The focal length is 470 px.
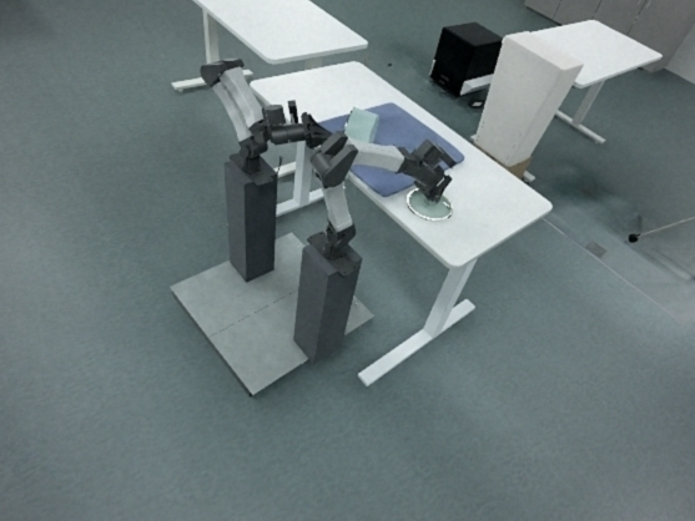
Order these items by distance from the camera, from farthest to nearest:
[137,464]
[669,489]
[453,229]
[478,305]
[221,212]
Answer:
[221,212], [478,305], [669,489], [137,464], [453,229]

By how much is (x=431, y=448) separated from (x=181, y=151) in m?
2.115

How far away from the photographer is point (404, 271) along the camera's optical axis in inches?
95.23

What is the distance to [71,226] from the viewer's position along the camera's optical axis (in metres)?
2.322

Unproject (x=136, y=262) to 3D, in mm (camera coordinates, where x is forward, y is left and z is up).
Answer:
(2229, 943, -9)

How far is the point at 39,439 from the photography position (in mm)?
1676

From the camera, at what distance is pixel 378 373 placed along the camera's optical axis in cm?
194.7

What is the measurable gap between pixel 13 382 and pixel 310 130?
1.389 metres

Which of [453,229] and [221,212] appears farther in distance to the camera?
[221,212]

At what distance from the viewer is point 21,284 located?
207.4 cm

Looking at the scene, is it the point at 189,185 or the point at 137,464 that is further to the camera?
the point at 189,185

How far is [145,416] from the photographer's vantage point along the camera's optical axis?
1.765 m

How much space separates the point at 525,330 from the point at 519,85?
1371 millimetres

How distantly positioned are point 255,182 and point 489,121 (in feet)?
5.616

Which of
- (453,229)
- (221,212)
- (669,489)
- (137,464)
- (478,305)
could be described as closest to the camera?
(453,229)

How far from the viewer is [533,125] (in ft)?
8.527

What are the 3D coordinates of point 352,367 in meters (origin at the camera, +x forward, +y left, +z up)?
(2.003, -0.026, -0.454)

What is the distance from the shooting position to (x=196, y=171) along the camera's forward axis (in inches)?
106.74

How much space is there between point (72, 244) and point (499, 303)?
203.7cm

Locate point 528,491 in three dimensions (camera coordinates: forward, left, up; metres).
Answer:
(1.733, -0.694, -0.886)

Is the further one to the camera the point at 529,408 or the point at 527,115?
the point at 527,115

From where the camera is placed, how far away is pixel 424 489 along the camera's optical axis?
169.9 centimetres

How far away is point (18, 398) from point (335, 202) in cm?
134.9
